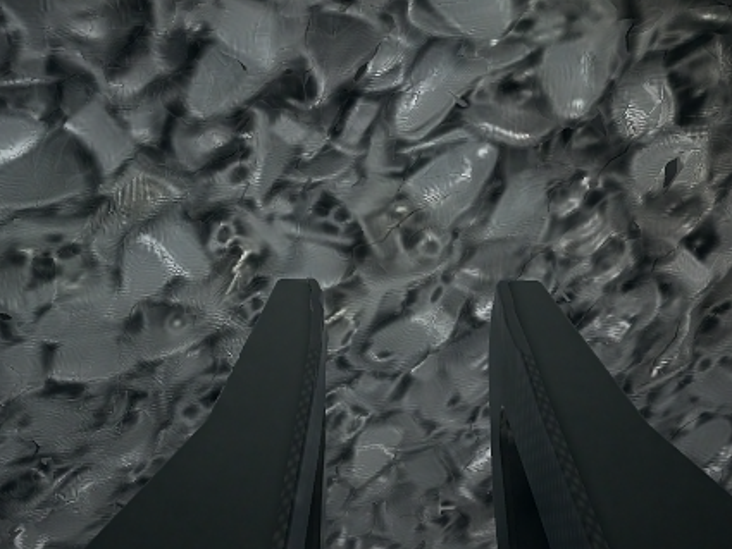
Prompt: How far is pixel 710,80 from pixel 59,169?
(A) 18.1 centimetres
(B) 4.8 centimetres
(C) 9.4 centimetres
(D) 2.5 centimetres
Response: (A) 18.1 centimetres

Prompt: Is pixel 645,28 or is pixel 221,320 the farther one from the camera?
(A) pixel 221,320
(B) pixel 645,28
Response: (A) pixel 221,320

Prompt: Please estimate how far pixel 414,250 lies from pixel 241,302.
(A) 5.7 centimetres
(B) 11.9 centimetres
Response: (A) 5.7 centimetres

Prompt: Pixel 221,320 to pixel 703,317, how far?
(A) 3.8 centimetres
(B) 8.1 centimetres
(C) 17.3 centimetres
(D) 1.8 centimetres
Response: (C) 17.3 centimetres

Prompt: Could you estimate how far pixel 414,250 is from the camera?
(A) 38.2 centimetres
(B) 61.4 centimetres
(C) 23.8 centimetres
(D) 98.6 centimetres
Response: (A) 38.2 centimetres

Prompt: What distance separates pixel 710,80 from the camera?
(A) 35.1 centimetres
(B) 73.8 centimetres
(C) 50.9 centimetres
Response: (A) 35.1 centimetres

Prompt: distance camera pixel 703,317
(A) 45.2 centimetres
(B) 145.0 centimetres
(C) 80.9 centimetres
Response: (A) 45.2 centimetres

